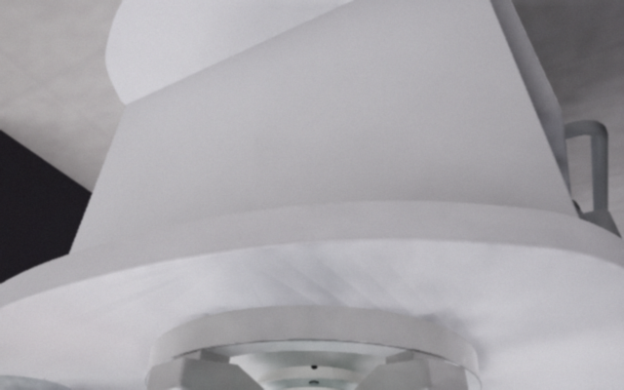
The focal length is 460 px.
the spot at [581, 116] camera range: 28.7 inches
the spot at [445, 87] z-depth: 8.6 inches
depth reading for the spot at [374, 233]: 4.2 inches
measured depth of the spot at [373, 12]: 11.1 inches
